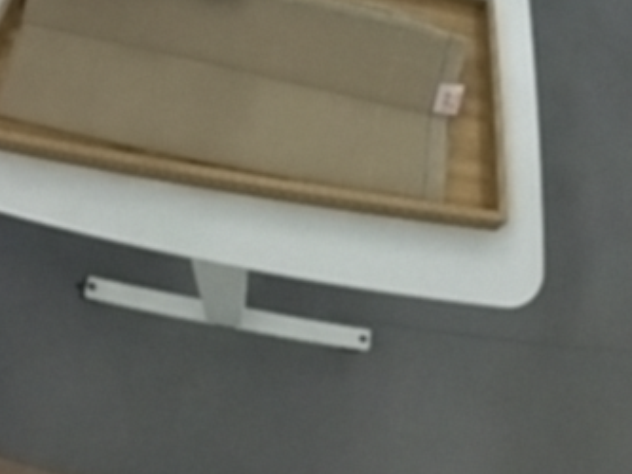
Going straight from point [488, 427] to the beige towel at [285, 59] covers 102.8 cm.
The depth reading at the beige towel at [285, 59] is 47.7 cm.
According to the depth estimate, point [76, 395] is 110.9 cm from the camera.
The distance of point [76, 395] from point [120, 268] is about 29.0 cm.
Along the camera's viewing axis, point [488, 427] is 121.8 cm out.
